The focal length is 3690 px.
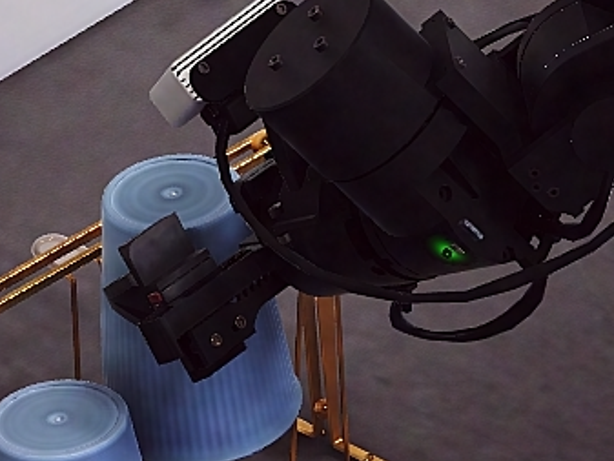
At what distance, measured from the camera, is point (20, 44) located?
199.9cm

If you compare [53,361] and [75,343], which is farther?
[53,361]

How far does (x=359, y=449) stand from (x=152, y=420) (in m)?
0.207

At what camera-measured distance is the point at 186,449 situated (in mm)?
1511

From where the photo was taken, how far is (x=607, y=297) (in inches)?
70.75

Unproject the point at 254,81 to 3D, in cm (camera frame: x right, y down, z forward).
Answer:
(-1.9, -5.4, 133.7)

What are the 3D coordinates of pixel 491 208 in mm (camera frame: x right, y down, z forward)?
(67, -8, 1350)

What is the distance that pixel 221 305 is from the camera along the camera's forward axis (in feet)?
4.604

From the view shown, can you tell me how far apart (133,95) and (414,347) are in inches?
11.12

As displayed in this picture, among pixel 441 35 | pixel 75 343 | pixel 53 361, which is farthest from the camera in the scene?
pixel 53 361

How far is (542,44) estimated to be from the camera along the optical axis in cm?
133.0

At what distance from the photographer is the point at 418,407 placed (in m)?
1.728

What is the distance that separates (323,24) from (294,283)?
132mm

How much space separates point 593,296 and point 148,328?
1.497 ft

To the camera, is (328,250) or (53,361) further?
(53,361)

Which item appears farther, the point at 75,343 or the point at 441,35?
the point at 75,343

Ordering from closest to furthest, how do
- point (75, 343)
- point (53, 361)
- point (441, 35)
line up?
1. point (441, 35)
2. point (75, 343)
3. point (53, 361)

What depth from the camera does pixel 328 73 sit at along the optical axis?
4.268 ft

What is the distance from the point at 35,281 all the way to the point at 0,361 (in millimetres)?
264

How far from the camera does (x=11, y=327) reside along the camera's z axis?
1.797 metres

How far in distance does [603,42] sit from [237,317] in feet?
0.648

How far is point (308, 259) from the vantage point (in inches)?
55.12

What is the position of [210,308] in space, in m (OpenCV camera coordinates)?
(-0.037, 0.030, 1.400)
